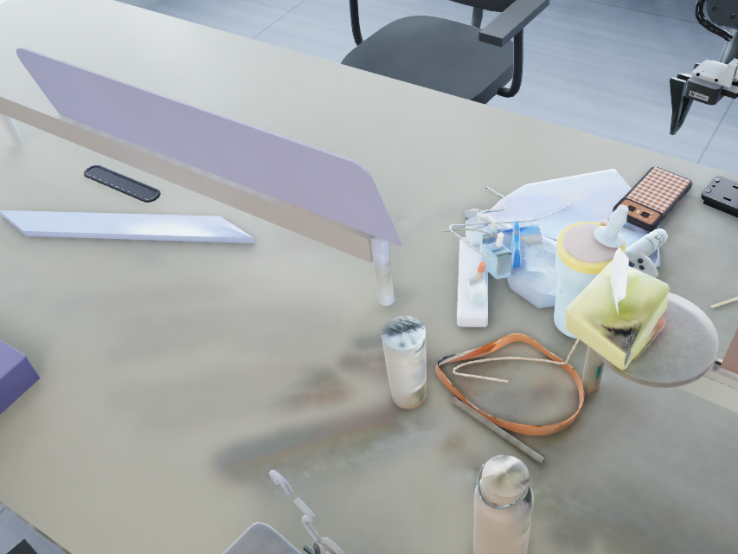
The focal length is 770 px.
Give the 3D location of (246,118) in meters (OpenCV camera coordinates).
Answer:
(-0.278, -0.359, 1.741)

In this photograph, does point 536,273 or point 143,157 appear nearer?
point 536,273

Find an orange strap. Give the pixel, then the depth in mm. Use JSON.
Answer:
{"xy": [555, 428], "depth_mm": 1104}

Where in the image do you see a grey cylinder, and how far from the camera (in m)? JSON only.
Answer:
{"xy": [408, 347], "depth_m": 1.053}

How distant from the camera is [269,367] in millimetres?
1242

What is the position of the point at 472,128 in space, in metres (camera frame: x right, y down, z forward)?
(0.223, -0.318, 1.639)

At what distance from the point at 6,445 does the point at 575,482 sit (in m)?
0.850

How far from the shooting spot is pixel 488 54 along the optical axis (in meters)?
2.326

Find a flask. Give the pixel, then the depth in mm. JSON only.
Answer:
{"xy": [507, 510], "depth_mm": 853}

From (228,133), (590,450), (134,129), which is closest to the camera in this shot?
(590,450)

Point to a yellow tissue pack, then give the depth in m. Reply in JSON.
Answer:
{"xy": [601, 318], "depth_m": 0.976}

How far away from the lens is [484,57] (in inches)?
91.26

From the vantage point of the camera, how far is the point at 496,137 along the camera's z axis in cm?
161.1

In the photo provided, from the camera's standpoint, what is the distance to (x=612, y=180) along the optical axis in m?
1.480

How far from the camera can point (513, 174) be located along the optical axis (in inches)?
59.92

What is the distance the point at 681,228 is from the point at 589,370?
1.384ft

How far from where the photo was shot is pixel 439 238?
55.67 inches

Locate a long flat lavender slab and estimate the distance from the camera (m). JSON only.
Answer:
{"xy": [219, 225], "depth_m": 1.472}

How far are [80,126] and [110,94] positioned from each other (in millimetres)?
179

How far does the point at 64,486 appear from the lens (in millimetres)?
1126

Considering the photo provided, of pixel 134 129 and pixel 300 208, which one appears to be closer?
pixel 300 208

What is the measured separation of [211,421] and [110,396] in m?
0.180
